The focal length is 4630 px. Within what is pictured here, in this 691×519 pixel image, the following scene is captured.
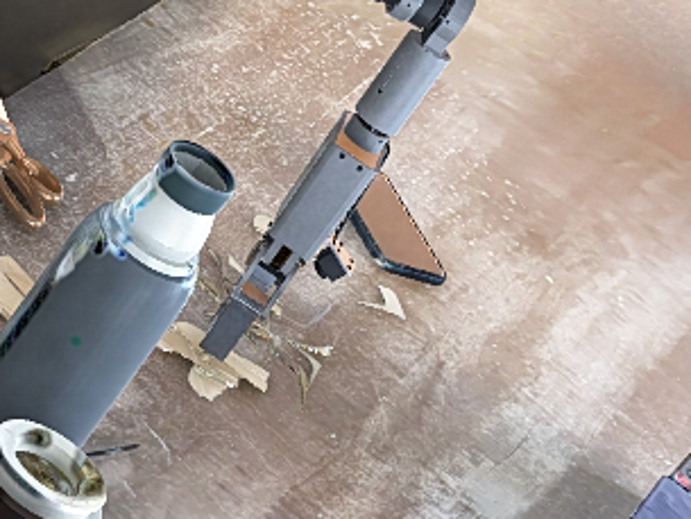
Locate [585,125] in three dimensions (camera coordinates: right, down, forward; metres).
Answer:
(0.239, -0.133, 4.601)

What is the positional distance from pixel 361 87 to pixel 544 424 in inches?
19.14

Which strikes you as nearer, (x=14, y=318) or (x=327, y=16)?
(x=14, y=318)

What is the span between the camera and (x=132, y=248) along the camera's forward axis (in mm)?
3235

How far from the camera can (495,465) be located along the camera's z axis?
3.883 m

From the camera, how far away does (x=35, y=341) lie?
3.270m

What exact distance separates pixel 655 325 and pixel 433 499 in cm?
60.3

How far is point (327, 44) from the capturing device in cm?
438.0

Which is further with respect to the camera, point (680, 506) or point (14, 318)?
point (680, 506)

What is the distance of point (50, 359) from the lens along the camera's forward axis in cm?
326.6

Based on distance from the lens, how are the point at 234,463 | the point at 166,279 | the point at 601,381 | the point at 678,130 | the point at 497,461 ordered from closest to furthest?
the point at 166,279, the point at 234,463, the point at 497,461, the point at 601,381, the point at 678,130

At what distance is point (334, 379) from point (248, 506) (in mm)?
282

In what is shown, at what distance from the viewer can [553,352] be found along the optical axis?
413.2cm

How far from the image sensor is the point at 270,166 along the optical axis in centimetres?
408.9

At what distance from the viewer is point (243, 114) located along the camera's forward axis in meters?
4.142

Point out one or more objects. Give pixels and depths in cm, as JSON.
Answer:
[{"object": "scissors", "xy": [39, 196], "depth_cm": 376.6}, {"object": "black phone", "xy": [381, 227], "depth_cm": 409.7}]

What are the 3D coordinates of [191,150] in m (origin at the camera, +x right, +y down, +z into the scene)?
(-0.109, -0.077, 3.262)

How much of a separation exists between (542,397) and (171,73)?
44.2 centimetres
